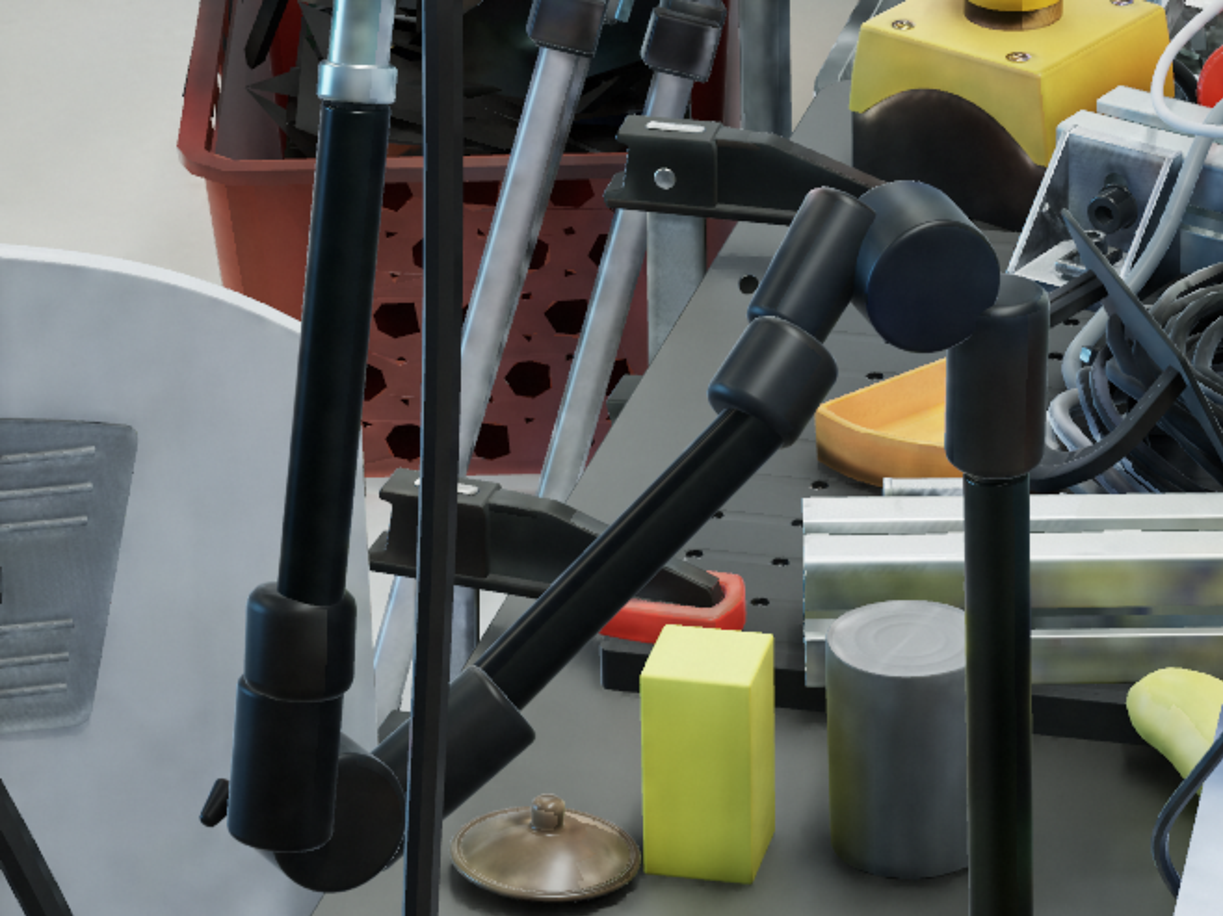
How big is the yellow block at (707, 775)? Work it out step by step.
True size ≈ 6.7 cm
Endpoints: (707, 628), (707, 880)
Apparent size = 880 − 628 = 252 px
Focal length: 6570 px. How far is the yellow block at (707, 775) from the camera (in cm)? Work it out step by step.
Depth = focal length × true size / apparent size = 6570 × 6.7 / 252 = 174.7 cm
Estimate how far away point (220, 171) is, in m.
3.407
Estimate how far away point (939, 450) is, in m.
1.908
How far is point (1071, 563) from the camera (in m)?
1.800
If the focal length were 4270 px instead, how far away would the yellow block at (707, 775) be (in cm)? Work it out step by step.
Depth = focal length × true size / apparent size = 4270 × 6.7 / 252 = 113.5 cm
